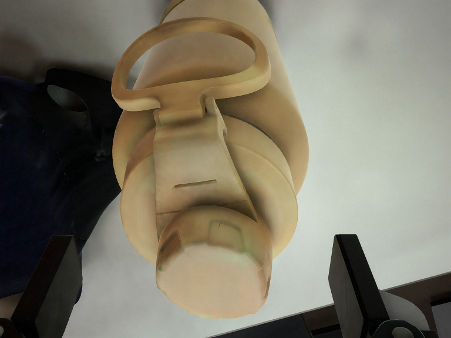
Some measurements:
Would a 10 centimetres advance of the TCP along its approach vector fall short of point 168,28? no
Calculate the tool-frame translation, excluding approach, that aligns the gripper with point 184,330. 4.3 centimetres left and 35.0 centimetres down
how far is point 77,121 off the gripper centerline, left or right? 11.7 centimetres left
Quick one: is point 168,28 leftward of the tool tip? yes
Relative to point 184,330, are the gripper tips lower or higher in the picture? higher
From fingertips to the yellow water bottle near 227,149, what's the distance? 3.2 centimetres
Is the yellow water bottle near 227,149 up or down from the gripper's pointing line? up
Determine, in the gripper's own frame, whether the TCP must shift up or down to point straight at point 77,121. down
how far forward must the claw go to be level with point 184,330 25.4 centimetres
